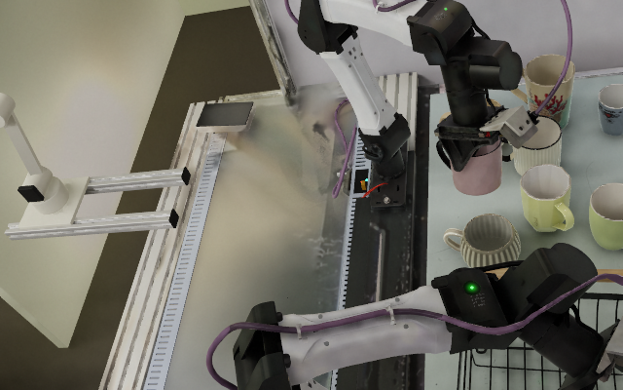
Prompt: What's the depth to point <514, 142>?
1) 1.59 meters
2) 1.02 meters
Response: 2

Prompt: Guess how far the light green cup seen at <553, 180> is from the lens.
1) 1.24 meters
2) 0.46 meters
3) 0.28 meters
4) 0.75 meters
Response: 1

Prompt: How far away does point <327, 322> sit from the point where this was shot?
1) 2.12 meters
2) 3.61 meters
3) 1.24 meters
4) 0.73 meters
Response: 4

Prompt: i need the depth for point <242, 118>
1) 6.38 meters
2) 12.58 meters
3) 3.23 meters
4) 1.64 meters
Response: 4

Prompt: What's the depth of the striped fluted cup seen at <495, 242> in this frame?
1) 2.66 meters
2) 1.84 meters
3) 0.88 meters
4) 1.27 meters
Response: 4

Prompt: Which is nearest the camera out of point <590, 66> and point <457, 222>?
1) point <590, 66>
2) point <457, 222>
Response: 2

